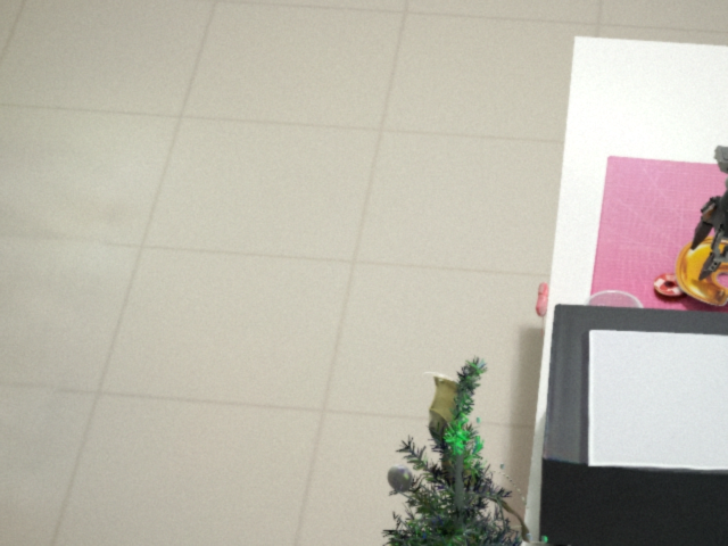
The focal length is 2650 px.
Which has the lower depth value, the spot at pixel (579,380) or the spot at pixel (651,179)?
the spot at pixel (579,380)

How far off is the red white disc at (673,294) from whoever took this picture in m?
around 4.45 m

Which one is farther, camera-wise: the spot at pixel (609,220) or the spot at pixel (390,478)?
the spot at pixel (609,220)

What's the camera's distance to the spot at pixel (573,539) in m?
around 4.03 m

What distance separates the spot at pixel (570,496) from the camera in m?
around 3.97 m

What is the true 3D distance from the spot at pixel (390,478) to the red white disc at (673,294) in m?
around 1.02 m

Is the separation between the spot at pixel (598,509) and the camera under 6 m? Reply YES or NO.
YES

